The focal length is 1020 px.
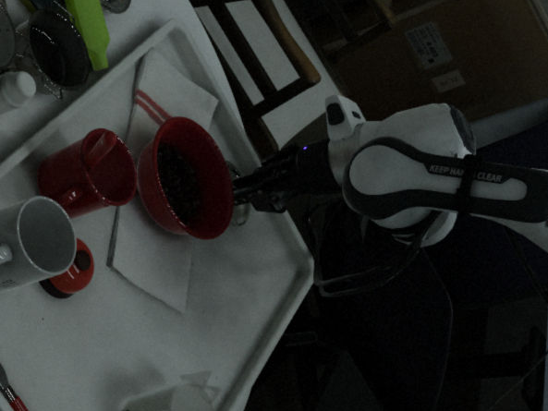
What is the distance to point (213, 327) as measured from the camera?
1.359m

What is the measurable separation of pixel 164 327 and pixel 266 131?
0.975 meters

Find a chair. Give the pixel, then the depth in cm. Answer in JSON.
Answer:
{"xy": [260, 18], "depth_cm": 245.5}

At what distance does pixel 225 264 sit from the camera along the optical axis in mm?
1422

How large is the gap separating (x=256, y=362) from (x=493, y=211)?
413 millimetres

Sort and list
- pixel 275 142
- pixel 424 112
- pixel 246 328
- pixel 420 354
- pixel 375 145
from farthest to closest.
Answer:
pixel 420 354 > pixel 275 142 > pixel 246 328 > pixel 424 112 > pixel 375 145

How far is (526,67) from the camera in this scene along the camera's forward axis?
10.513ft

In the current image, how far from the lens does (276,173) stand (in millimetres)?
1430

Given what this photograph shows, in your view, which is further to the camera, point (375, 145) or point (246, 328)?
point (246, 328)

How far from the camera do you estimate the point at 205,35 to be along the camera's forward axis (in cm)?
154.9

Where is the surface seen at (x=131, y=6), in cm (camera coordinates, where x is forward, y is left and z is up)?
(140.7, 19.6, 27.4)

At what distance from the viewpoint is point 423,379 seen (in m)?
2.449

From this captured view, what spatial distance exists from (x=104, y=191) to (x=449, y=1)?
2.130 metres

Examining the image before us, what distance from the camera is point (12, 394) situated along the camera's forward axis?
1.024m

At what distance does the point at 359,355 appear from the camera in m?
2.293

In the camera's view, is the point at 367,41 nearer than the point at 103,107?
No

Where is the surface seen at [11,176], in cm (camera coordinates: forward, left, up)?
(111.8, 29.0, 3.2)

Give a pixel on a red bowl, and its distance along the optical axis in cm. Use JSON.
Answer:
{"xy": [200, 158], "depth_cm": 137.6}

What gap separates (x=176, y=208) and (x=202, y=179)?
77mm
